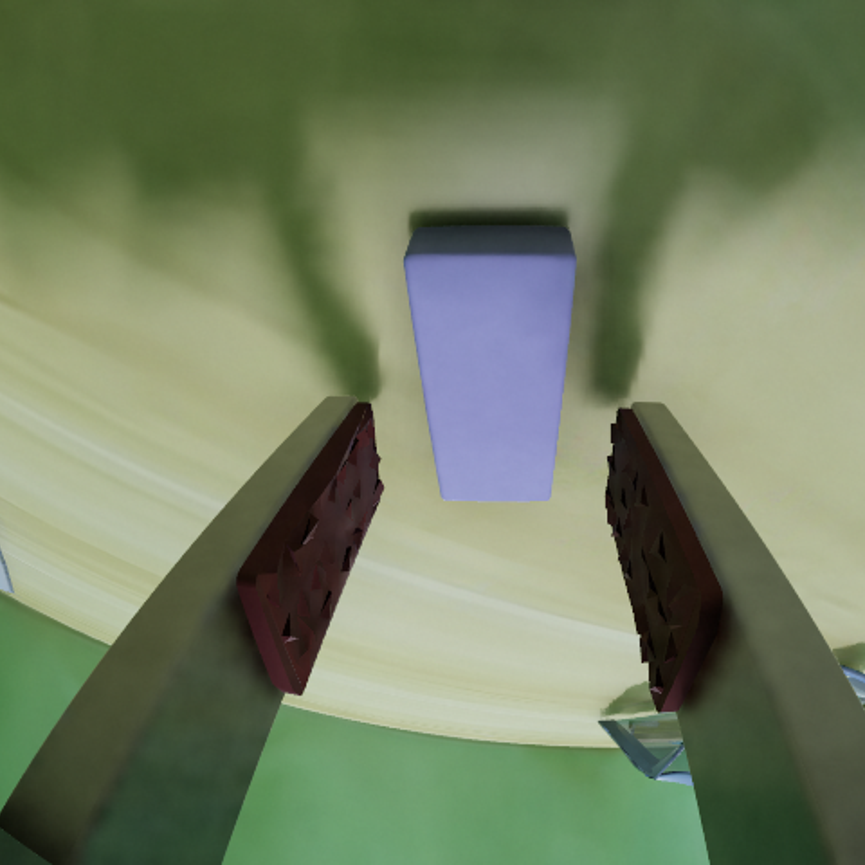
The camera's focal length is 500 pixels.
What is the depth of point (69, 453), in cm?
10.5
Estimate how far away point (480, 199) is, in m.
0.060
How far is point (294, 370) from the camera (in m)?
0.083
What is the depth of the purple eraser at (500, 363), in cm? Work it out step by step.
Physical size ≈ 2.1 cm
Opposite edges: (418, 363), (565, 363)
Size in the image = 565 - 418 = 147 px
Depth = focal length × physical size / size in the image = 500 × 2.1 / 147 = 7.1 cm
